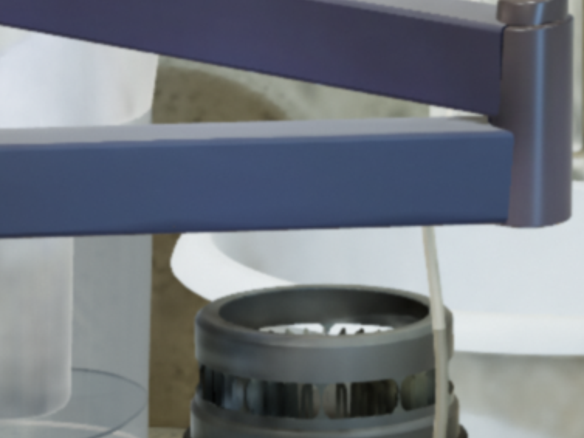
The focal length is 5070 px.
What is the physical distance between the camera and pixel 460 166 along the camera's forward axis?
125.4cm

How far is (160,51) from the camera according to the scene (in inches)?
52.68

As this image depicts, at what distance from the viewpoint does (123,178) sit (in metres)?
1.24

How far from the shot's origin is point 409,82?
127.7 cm

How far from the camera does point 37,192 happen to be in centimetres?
123.9

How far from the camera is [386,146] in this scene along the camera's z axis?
1.25 metres

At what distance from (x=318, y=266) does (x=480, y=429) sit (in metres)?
0.22

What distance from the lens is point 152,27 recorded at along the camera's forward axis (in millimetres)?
1338

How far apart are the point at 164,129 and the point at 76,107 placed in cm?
88.1

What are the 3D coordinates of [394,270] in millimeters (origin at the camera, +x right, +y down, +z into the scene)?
(46, 23, 2301)

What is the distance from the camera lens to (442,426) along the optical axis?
1.51 metres

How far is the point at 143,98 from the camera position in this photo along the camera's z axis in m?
2.19

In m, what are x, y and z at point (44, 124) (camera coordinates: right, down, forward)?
(-0.104, -0.040, 2.130)

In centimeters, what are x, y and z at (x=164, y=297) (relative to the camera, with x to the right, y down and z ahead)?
(-6.0, 3.7, 238.5)
